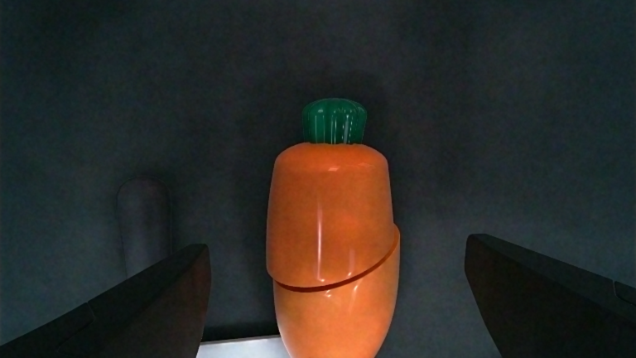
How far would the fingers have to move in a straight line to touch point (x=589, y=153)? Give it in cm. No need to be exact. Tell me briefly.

Point (x=589, y=153) is located 9 cm from the end effector's fingertips.

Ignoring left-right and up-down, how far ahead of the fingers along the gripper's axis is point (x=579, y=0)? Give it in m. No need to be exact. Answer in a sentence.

The forward offset of point (x=579, y=0) from the gripper's fingertips along the gripper's pointing direction is 0.04 m.

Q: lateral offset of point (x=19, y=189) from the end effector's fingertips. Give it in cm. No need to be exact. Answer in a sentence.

Relative to the jaws, the side-to-side position of point (x=19, y=189) is 10 cm to the left.

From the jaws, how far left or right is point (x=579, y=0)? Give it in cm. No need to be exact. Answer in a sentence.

In the left-right direction, point (x=579, y=0) is displaced from the claw by 8 cm to the right.

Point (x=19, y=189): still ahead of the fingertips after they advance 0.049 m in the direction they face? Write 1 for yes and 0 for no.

0

